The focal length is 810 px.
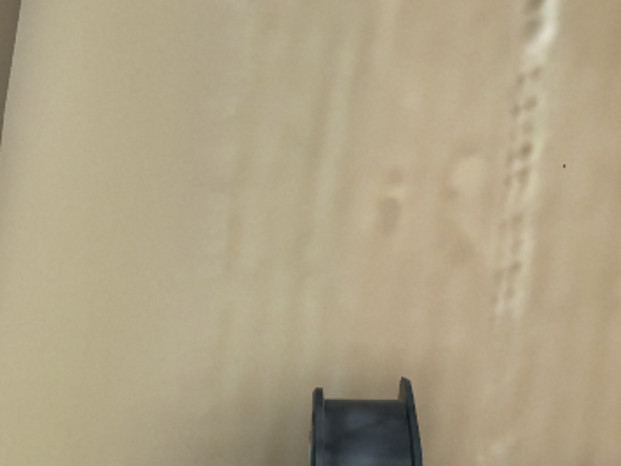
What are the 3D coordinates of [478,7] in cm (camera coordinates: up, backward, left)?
(5.0, -18.3, -3.7)

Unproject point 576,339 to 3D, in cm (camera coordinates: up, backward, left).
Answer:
(-2.4, -18.3, -6.0)

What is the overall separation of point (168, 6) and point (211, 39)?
12 mm

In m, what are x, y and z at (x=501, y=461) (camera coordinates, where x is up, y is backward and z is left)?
(-0.052, -0.183, -0.044)

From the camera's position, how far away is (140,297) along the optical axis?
184mm

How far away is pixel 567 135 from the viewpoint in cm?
18.3

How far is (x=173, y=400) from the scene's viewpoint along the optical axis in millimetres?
184

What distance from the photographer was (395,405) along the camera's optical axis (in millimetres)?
168

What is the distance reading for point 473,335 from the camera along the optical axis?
18.3cm

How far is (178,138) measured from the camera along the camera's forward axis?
7.23 inches

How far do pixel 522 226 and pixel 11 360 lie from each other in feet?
0.394

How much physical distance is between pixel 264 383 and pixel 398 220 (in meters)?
0.048

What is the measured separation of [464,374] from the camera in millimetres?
183

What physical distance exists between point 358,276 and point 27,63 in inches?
3.48

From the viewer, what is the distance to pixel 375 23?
0.183 m

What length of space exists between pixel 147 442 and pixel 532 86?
0.119 m

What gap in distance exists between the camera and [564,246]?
0.600 ft
